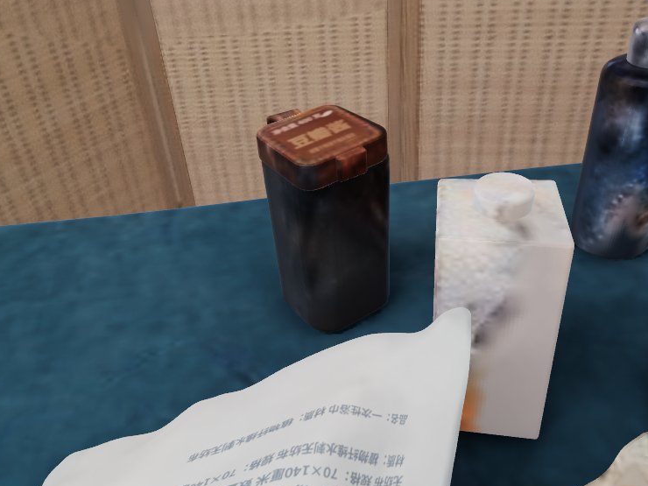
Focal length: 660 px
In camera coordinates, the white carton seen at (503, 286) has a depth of 27 cm.
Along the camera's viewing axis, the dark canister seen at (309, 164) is 32 cm out.
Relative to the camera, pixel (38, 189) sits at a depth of 118 cm.
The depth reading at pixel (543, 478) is 31 cm.
